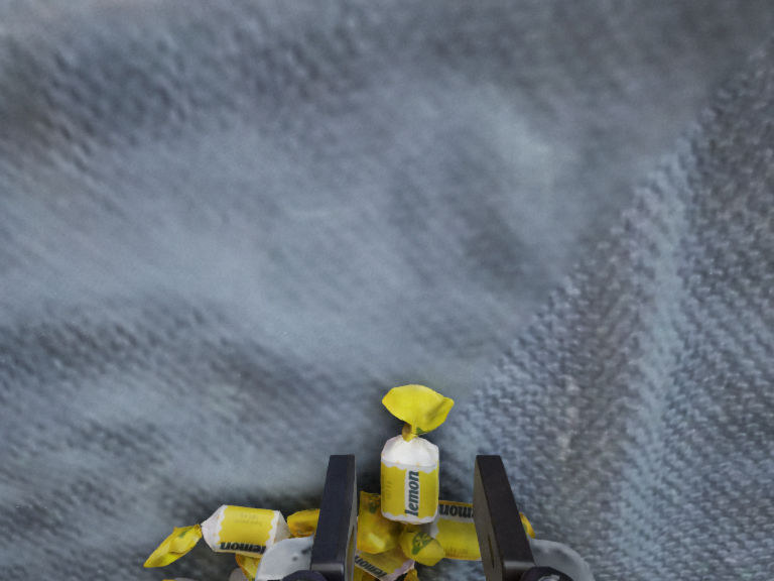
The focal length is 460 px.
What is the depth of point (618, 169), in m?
0.113
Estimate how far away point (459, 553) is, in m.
0.133
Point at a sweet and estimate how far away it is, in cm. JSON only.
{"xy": [402, 500], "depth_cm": 12.7}
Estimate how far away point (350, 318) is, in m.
0.126
